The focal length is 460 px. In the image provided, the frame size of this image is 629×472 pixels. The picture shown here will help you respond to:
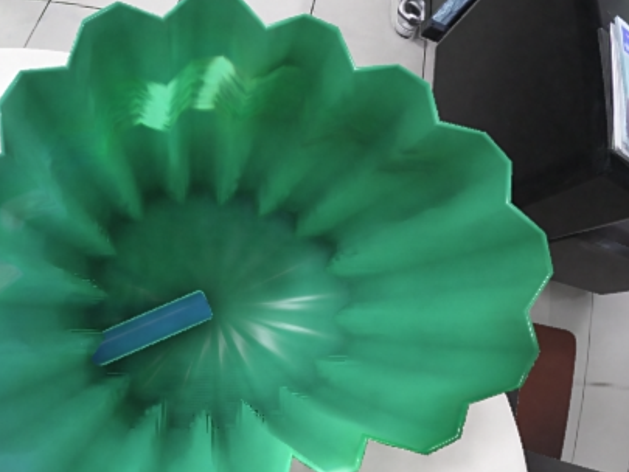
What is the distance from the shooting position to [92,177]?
0.140m

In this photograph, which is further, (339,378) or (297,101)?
(339,378)

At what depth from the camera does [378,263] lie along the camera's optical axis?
0.553ft

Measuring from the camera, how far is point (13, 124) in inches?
3.31

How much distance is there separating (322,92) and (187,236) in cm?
8.9

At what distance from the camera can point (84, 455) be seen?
11.6 centimetres

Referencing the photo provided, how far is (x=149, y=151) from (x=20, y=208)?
2.33 inches

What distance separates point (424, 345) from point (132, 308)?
4.36 inches

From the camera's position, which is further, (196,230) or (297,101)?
(196,230)

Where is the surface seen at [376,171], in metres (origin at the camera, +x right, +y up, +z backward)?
(0.019, 0.019, -0.135)

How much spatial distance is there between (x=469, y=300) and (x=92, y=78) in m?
0.120

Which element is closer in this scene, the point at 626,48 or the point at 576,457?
the point at 626,48

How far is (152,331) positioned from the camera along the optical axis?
0.160 metres

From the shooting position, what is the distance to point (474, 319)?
0.120 metres

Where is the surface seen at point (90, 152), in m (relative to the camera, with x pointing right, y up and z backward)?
(-0.067, 0.026, -0.125)

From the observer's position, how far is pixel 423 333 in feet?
0.483

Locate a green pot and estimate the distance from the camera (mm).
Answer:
(381, 250), 161 mm

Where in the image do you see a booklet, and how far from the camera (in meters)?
(606, 69), 0.628 meters

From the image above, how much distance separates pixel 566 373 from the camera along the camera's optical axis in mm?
1325
